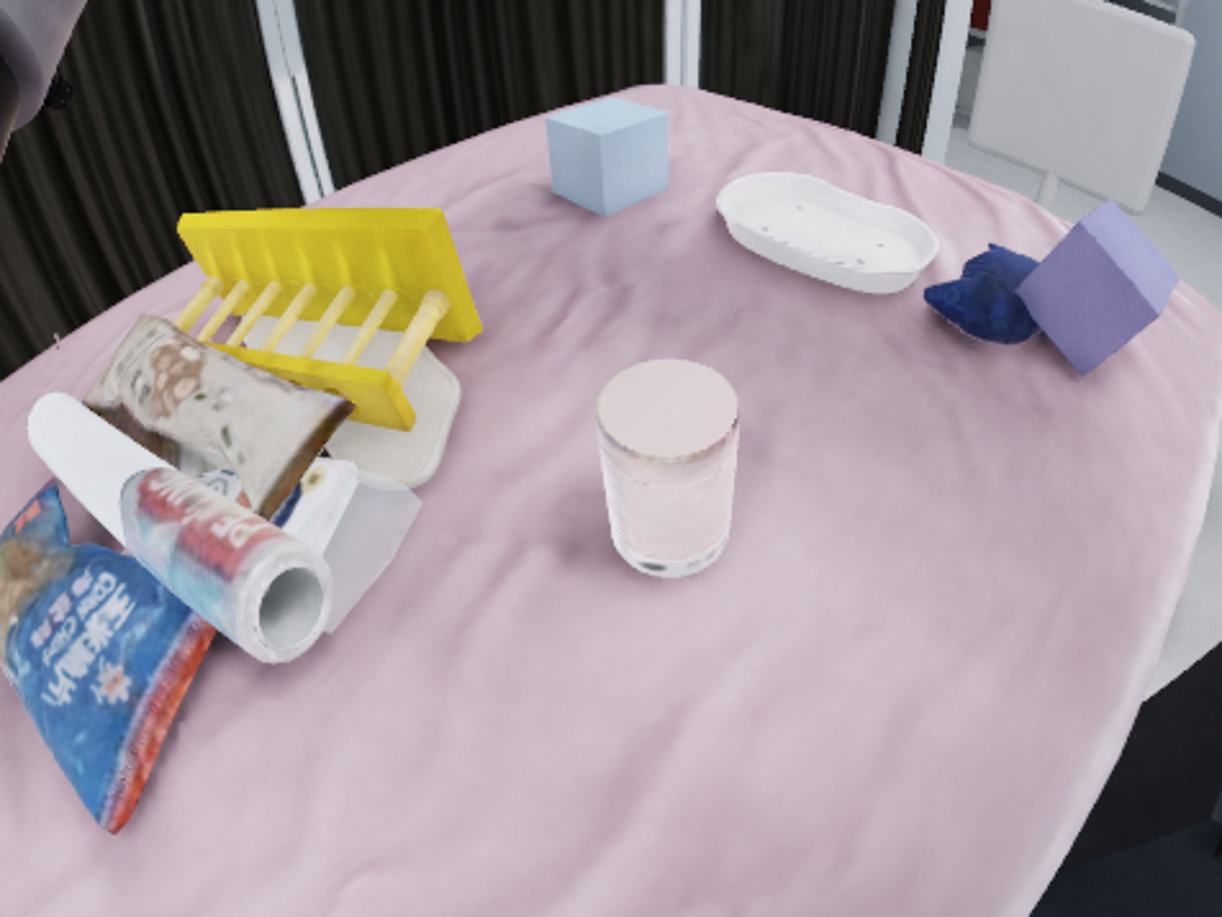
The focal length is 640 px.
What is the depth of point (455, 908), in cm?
14.7
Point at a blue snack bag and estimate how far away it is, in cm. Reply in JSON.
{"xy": [75, 625], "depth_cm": 17.3}
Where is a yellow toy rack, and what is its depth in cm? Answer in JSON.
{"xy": [275, 253], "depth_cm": 32.2}
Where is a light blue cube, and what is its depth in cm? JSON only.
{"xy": [612, 132], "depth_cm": 43.9}
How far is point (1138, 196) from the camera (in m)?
0.902
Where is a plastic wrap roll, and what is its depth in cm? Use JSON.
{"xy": [163, 532], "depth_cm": 18.0}
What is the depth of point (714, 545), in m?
0.245
